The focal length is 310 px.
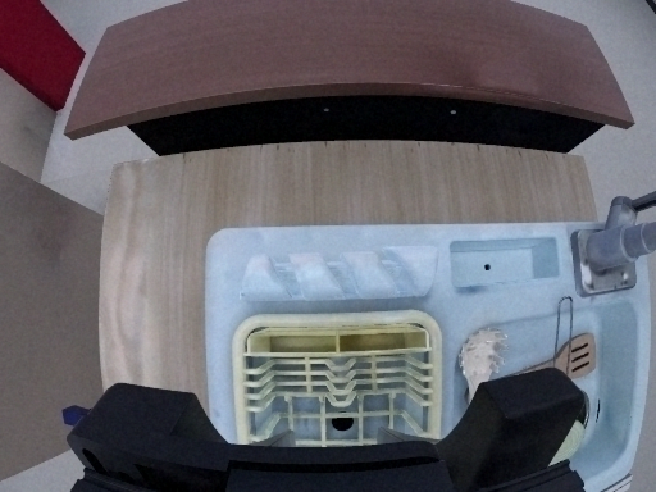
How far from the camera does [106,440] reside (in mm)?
33

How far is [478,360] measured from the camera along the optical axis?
0.210 metres

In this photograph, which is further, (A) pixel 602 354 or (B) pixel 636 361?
(A) pixel 602 354

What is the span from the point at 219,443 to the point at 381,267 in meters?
0.151

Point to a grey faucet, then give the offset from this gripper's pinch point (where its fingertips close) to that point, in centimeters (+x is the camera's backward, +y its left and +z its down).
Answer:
(614, 244), offset (-1.7, -19.7, -9.7)

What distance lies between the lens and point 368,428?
9.03 inches

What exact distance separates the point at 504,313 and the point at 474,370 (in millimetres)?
53

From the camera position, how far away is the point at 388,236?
0.662ft

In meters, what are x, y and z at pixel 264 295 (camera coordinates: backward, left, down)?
(-0.188, 0.039, 0.030)

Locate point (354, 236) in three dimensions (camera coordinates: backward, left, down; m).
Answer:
(-0.202, -0.017, -0.006)

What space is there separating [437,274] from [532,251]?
11.2cm

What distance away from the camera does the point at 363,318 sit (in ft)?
0.608

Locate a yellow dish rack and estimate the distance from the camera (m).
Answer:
(373, 338), 0.222 m

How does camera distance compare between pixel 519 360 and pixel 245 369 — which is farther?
pixel 519 360

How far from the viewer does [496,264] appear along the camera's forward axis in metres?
0.234

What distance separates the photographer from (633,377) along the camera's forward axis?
0.178 metres

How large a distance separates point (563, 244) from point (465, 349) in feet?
0.371

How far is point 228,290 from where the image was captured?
19.8 cm
